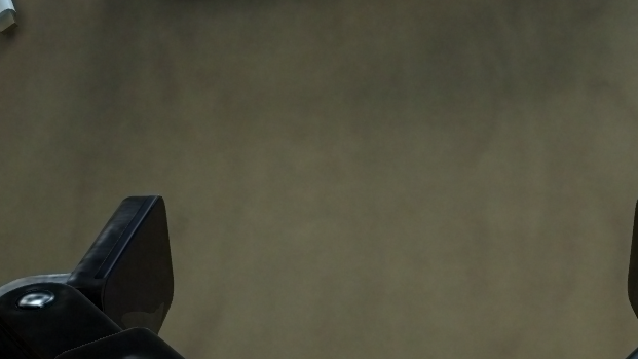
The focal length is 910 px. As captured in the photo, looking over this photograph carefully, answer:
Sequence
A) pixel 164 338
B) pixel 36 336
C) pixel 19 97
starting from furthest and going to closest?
pixel 19 97, pixel 164 338, pixel 36 336

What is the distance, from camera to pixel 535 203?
282 mm

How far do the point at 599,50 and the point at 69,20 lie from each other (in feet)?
0.801

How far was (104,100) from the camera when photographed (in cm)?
38.7

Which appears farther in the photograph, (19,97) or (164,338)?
(19,97)

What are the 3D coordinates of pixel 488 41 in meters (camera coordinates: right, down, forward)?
(0.061, -0.050, 0.324)

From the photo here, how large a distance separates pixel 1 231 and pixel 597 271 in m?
0.232

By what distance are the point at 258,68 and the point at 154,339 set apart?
0.263 metres

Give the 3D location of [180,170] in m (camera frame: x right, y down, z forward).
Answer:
(-0.052, -0.004, 0.349)

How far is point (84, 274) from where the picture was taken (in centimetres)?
13.8

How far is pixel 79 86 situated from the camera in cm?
39.7

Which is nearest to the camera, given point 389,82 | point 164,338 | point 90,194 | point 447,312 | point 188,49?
point 447,312

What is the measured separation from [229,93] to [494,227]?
0.129 m

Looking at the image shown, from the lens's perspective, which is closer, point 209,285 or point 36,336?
point 36,336

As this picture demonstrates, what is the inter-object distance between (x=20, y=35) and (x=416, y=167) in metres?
0.222

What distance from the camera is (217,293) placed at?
0.312 meters

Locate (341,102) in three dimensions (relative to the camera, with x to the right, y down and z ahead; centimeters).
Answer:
(0.8, -2.9, 33.6)

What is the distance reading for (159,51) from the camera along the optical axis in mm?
390

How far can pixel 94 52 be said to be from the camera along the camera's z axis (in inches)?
15.98

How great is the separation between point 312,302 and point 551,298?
0.077m

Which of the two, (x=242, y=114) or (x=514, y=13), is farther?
(x=242, y=114)

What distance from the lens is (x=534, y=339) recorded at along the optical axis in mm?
258

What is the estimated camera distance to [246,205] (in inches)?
12.88
